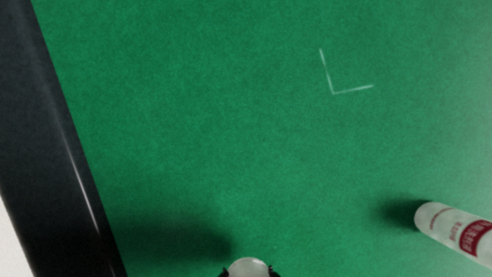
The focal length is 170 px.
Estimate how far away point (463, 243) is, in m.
0.11
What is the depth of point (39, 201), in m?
0.13
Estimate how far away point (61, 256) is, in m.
0.13
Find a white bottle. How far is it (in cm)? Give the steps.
Pixel: (491, 245)
Edge pixels: (467, 257), (483, 218)
Span in pixels = √((483 - 467)² + (257 - 218)²) = 42 px
Actual span ≈ 2.6 cm
Distance = focal length × actual span / span in pixels = 170 × 2.6 / 42 = 10.5 cm
